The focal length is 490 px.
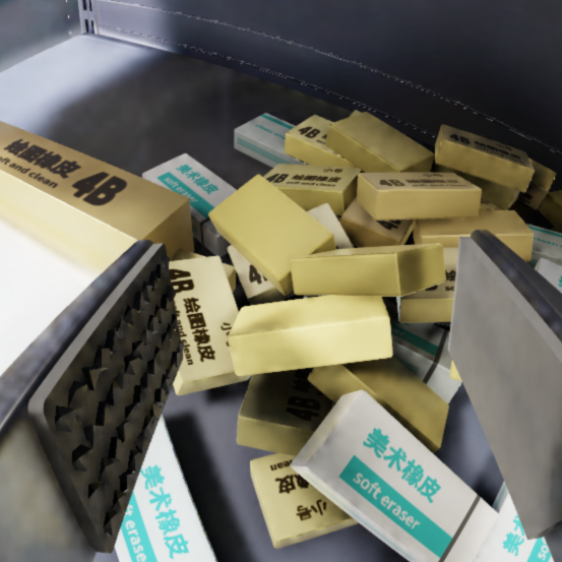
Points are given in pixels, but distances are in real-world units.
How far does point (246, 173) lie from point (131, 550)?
0.158 metres

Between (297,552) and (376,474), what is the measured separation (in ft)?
0.109

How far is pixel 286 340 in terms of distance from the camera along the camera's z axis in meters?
0.110

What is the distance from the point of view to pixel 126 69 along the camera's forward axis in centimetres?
28.5

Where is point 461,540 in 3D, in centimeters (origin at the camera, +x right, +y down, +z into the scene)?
(4.2, 6.1, 9.9)

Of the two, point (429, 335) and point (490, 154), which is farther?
point (490, 154)

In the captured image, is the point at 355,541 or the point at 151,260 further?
the point at 355,541

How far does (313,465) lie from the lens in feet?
0.313

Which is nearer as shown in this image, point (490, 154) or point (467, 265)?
point (467, 265)

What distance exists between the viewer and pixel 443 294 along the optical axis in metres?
0.131

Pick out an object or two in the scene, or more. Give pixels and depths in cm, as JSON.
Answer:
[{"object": "white eraser", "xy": [421, 502], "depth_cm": 10.0}, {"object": "yellow eraser", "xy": [272, 331], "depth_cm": 10.9}]

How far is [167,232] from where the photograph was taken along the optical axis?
0.156 m

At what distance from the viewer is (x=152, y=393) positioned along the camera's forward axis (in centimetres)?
7.9

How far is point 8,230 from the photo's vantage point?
0.594 feet

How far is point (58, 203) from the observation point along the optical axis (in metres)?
0.192

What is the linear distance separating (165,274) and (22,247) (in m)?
0.117

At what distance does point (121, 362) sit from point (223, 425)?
0.242 ft

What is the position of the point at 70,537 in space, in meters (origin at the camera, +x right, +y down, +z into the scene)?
(-0.025, 0.029, 0.049)
